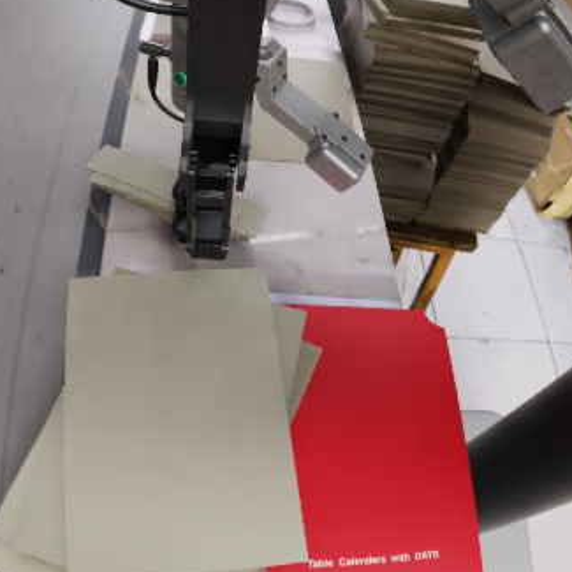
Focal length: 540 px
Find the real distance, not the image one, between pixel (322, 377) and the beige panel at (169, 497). about 7.5 inches
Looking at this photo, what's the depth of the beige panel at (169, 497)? about 13.0 inches
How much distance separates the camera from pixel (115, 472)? about 13.1 inches
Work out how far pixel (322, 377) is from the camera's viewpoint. about 18.7 inches
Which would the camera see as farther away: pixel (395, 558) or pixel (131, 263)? pixel (131, 263)
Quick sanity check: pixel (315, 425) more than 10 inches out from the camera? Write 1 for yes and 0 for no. 1
